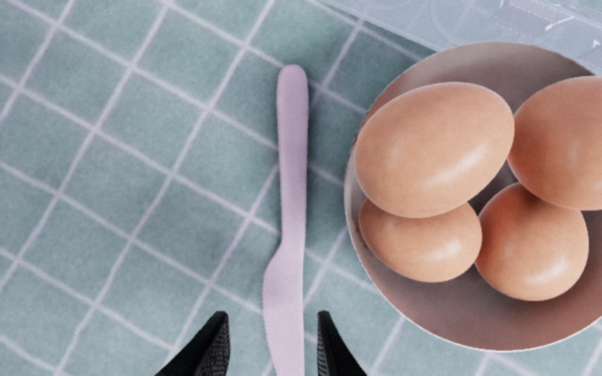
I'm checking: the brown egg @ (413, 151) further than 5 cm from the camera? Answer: yes
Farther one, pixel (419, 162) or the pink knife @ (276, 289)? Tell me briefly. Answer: For pixel (419, 162) versus the pink knife @ (276, 289), the deeper object is the pink knife @ (276, 289).
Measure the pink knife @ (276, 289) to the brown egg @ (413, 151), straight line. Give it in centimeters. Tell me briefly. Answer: The estimated distance from the brown egg @ (413, 151) to the pink knife @ (276, 289) is 10.4 cm.
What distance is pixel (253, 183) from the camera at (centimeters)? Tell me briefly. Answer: The camera sees pixel (253, 183) at a depth of 16.4 cm.
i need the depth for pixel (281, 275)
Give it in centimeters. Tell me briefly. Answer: In this image, the depth of pixel (281, 275) is roughly 15.9 cm.
